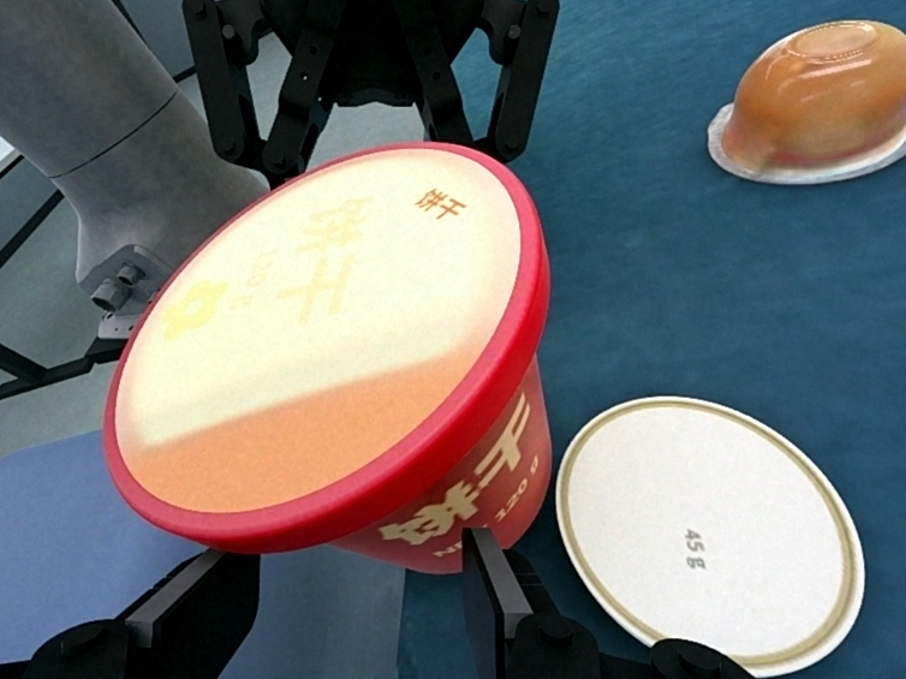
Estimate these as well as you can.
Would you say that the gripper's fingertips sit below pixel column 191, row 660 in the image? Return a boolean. False.
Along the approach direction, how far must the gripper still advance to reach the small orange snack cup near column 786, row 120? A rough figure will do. Estimated 10 cm.
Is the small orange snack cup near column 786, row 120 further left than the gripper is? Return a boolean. false
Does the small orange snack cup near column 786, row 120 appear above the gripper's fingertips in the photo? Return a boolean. True.
